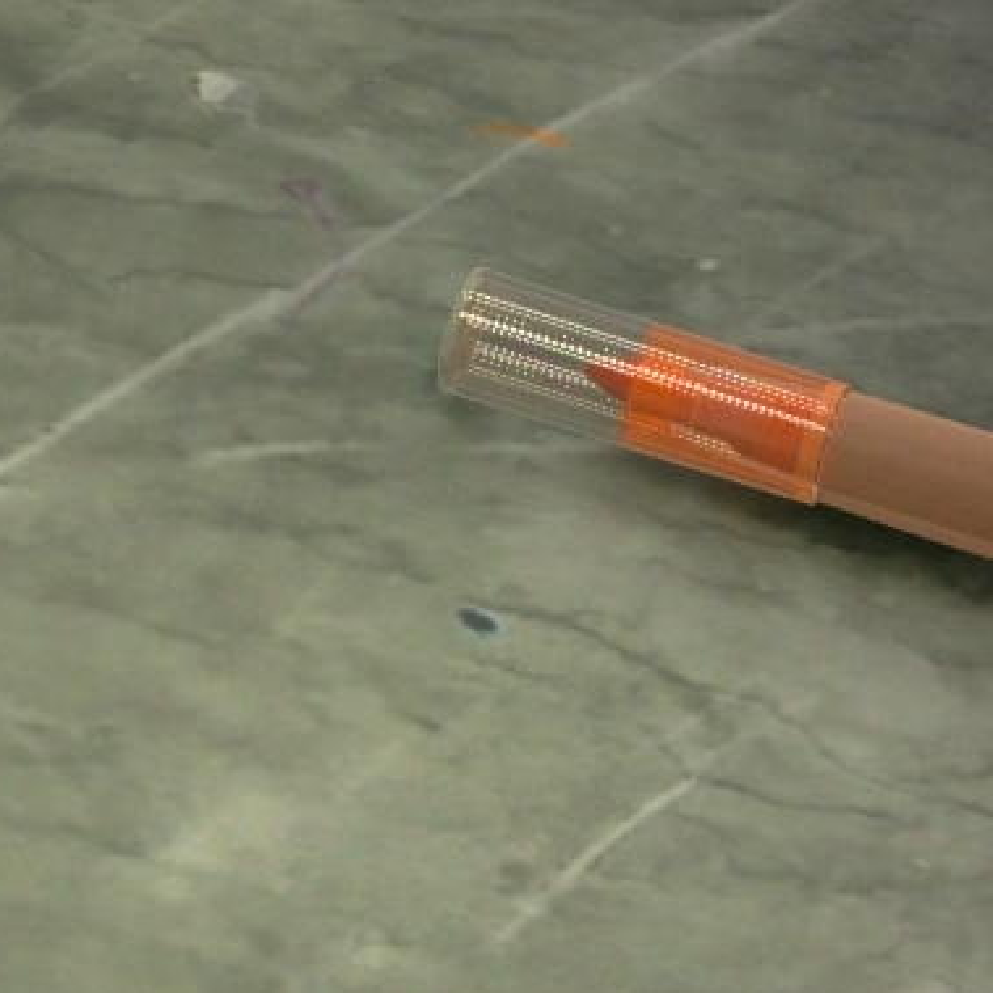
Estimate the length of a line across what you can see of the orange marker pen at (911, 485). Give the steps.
True size: about 1.2 cm
Edge pixels: (898, 528), (933, 416)
Size in pixels = sqrt((933 - 898)^2 + (528 - 416)^2) = 117 px
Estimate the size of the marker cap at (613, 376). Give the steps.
True size: about 3.9 cm
Edge pixels: (448, 324), (822, 443)
Size in pixels = sqrt((822 - 448)^2 + (443 - 324)^2) = 392 px
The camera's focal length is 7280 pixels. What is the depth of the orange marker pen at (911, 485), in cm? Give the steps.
Depth = focal length * true size / size in pixels = 7280 * 1.2 / 117 = 74.7 cm
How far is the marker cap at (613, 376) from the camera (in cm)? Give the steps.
Depth = focal length * true size / size in pixels = 7280 * 3.9 / 392 = 72.4 cm
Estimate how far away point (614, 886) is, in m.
0.686
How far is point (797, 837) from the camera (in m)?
0.693
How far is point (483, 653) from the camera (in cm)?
70.9
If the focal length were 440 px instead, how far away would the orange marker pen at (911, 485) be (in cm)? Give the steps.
Depth = focal length * true size / size in pixels = 440 * 1.2 / 117 = 4.5 cm
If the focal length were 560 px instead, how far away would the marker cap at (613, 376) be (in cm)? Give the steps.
Depth = focal length * true size / size in pixels = 560 * 3.9 / 392 = 5.6 cm
